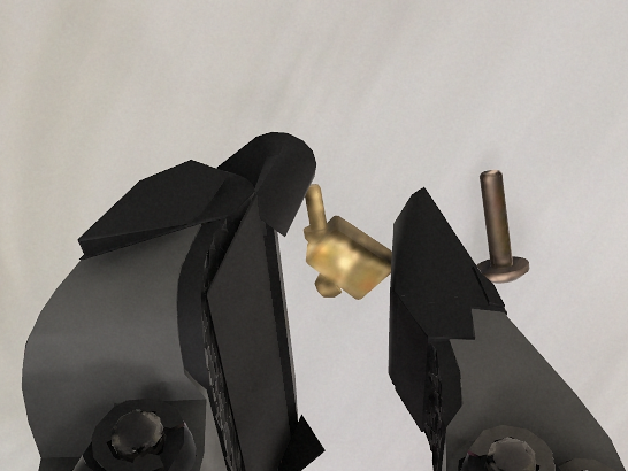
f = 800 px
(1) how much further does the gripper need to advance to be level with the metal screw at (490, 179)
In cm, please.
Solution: About 3 cm.
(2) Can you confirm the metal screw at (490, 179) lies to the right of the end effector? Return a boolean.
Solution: true
